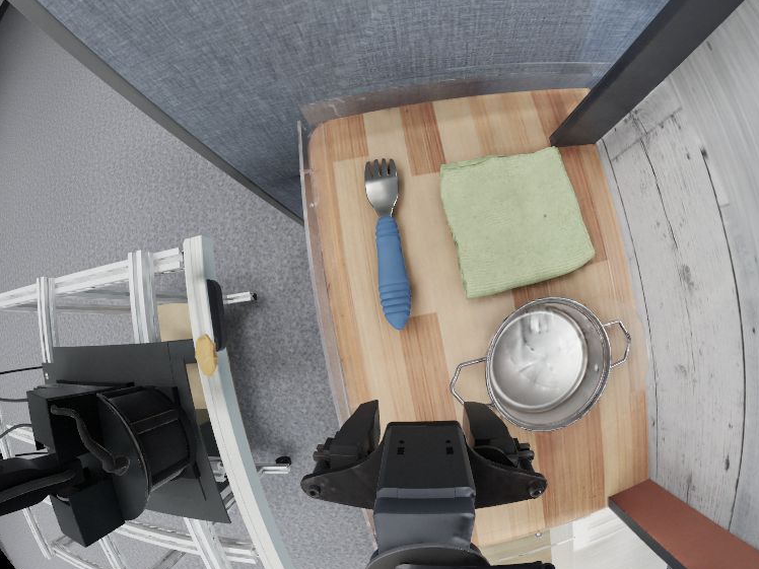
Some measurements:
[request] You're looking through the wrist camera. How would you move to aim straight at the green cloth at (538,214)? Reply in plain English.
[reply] Roughly 9.0cm right and 11.7cm up.
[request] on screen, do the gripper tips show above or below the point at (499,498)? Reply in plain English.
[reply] In the photo, the gripper tips are above the point at (499,498).
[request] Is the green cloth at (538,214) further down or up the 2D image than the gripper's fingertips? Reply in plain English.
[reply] The green cloth at (538,214) is further up in the 2D image.
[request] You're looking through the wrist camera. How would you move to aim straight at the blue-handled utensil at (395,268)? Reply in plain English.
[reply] Roughly 1.9cm left and 7.7cm up.
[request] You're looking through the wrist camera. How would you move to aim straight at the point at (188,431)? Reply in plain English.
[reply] Roughly 19.4cm left and 6.0cm down.
